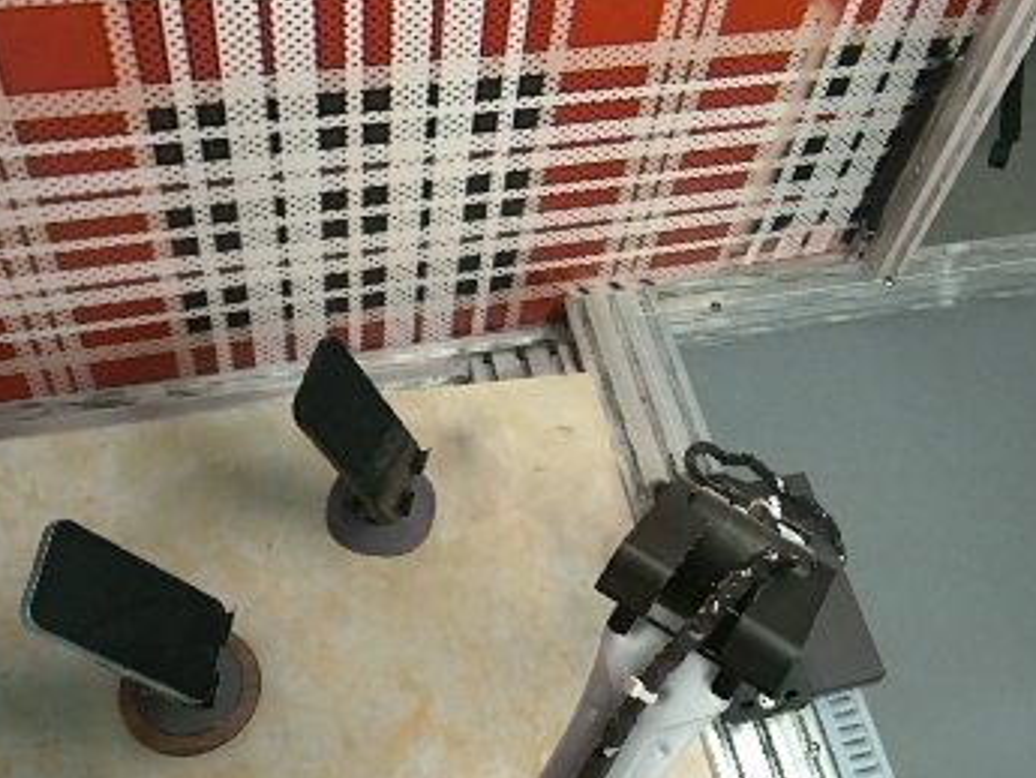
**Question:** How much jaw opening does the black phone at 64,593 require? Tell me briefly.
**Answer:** Close to 0.072 m.

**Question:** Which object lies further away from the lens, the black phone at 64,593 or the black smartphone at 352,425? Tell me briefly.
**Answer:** the black smartphone

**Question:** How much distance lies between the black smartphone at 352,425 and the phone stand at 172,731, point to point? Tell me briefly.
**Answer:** About 0.240 m.

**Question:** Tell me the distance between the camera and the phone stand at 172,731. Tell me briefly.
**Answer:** 0.884 m or so.

